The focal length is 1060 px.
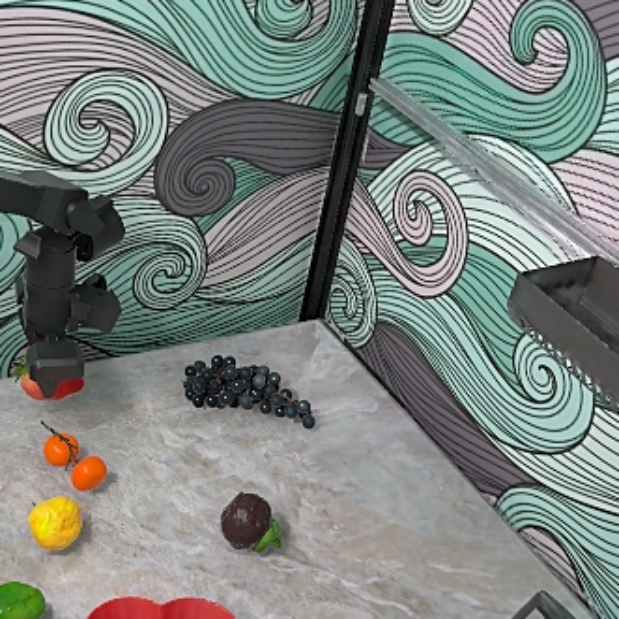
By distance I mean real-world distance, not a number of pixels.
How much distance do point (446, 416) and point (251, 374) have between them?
0.908 feet

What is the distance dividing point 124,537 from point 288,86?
2.079 ft

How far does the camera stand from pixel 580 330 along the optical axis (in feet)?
3.315

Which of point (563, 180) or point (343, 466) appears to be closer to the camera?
point (563, 180)

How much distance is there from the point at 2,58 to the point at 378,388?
26.83 inches

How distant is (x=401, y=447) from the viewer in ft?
4.629

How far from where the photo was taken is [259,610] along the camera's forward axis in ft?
3.744

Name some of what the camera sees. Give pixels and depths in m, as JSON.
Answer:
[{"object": "dark purple round fruit", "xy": [257, 528], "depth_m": 1.177}, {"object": "green lime", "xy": [2, 614], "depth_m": 1.020}, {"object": "small orange fruits", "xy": [58, 446], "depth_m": 1.250}]

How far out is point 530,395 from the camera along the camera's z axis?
4.315 ft

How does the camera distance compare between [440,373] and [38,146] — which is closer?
[38,146]

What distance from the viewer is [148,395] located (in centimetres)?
140.5

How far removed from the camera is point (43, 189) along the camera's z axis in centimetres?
110.0

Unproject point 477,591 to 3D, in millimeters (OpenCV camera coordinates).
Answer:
(191, 322, 1224)

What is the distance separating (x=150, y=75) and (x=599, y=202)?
0.561 meters

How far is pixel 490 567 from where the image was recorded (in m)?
1.260

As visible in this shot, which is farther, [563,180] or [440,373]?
[440,373]

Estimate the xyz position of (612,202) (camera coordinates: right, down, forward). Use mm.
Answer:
(325, -115, 1152)

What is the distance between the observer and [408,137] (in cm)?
142.9
